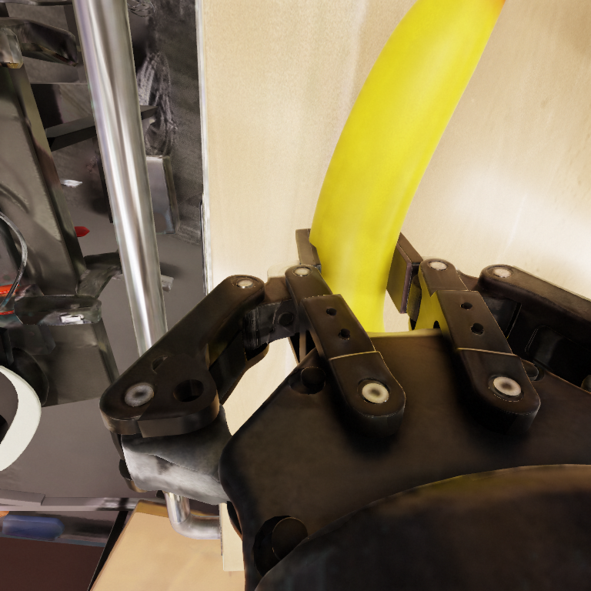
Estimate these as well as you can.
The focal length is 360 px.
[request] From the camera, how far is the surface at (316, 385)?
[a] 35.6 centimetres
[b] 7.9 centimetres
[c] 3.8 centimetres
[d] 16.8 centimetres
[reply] b
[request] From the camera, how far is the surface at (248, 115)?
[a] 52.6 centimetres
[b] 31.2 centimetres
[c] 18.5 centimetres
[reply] c
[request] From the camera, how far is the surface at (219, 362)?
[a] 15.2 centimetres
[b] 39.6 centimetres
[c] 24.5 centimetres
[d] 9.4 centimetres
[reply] d
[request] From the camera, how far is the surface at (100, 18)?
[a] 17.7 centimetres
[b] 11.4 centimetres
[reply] a
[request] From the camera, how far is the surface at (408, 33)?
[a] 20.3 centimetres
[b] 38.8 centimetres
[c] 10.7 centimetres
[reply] c
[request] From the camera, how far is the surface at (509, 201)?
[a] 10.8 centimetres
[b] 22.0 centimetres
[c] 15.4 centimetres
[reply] b
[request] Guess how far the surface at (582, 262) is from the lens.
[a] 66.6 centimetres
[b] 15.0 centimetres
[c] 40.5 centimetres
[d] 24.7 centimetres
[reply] d
